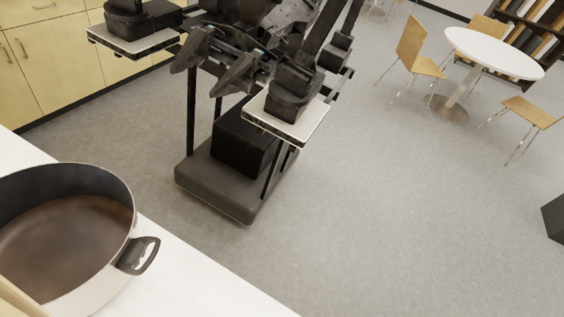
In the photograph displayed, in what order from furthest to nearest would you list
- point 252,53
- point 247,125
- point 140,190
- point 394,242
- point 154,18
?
1. point 394,242
2. point 140,190
3. point 247,125
4. point 154,18
5. point 252,53

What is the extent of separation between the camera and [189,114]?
4.805ft

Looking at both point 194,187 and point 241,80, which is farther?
point 194,187

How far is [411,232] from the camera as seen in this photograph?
6.443ft

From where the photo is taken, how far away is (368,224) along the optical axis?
1.927m

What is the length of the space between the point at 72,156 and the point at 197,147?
793 millimetres

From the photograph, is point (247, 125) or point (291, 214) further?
point (291, 214)

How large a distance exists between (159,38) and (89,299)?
0.785m

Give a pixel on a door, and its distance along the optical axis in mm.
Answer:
[60, 76], 1758 mm

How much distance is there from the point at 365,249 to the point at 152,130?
5.598 feet

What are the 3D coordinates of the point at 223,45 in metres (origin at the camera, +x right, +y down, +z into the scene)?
(-0.092, -0.177, 0.441)

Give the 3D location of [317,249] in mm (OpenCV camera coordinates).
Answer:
(217, 558, 1714)

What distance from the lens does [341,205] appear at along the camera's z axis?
199.1 cm

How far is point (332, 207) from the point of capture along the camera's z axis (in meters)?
1.960

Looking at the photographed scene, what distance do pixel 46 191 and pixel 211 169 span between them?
1.048 m

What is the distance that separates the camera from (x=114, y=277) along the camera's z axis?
0.525 meters

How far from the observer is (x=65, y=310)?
1.545ft

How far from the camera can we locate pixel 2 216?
0.586m
